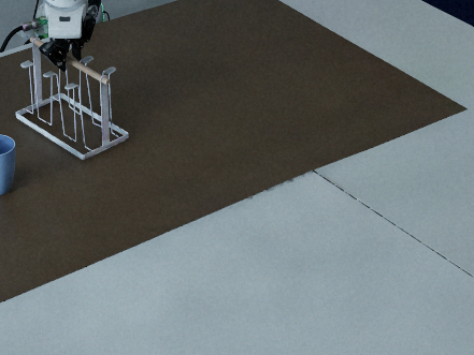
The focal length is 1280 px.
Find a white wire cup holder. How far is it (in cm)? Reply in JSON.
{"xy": [38, 94], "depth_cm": 283.6}
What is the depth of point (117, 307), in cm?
230.3
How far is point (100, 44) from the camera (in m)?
3.109
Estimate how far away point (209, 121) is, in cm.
283.2
